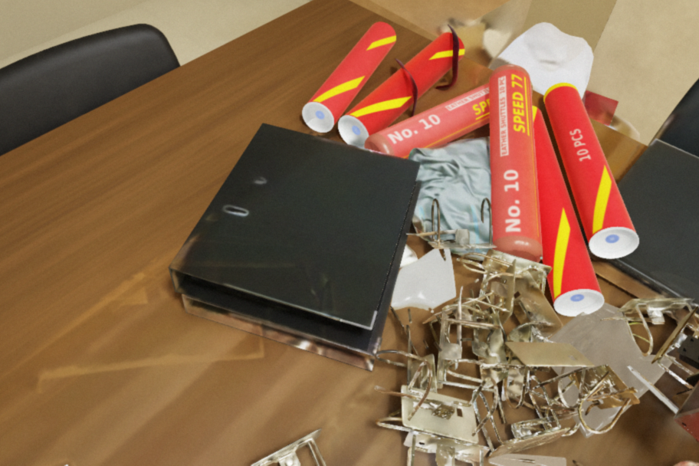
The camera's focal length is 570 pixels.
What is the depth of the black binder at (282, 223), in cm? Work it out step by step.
Actual size ≈ 28.3 cm
Endpoints: (210, 202), (394, 257)
Size in pixels = √((394 − 210)² + (257 − 202)²) = 192 px
Distance from the camera = focal length × actual size ÷ size in pixels = 570 × 28.3 ÷ 192 = 84.0 cm
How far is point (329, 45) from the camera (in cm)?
135.4
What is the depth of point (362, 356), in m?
0.80
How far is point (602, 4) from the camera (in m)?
1.99
